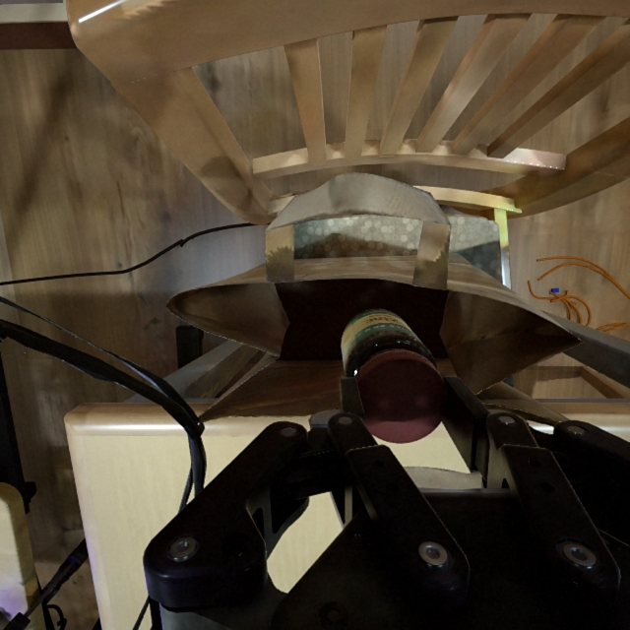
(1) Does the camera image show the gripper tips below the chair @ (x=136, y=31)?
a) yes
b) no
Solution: a
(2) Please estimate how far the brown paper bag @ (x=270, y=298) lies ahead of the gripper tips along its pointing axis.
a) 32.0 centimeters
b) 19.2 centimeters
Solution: a
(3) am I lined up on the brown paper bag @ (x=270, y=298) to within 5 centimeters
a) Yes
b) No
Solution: b
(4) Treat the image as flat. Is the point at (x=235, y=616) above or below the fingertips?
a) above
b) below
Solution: b
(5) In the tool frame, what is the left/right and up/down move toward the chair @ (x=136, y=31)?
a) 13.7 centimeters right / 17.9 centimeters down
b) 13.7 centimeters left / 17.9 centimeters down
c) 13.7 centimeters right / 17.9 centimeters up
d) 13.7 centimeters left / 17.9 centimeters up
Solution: d
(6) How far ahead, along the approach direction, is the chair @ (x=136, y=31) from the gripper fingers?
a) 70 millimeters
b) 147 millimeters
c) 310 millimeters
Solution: a
